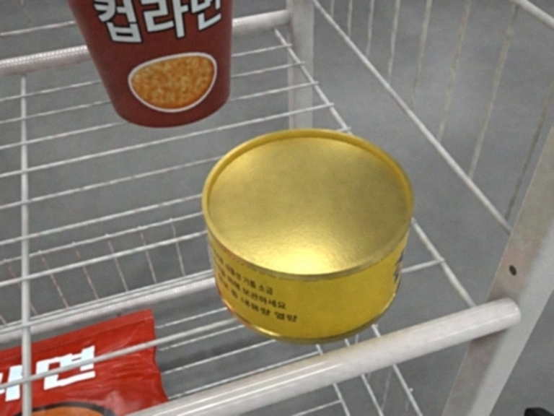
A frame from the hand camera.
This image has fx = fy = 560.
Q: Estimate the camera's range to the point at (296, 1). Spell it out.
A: Thirty-six centimetres.
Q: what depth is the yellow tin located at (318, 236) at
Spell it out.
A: Nineteen centimetres.
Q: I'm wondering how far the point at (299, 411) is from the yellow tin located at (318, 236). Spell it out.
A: Thirty-eight centimetres.
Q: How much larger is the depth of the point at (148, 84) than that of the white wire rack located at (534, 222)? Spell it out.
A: Nine centimetres.
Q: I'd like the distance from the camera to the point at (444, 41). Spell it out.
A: Ninety-nine centimetres.
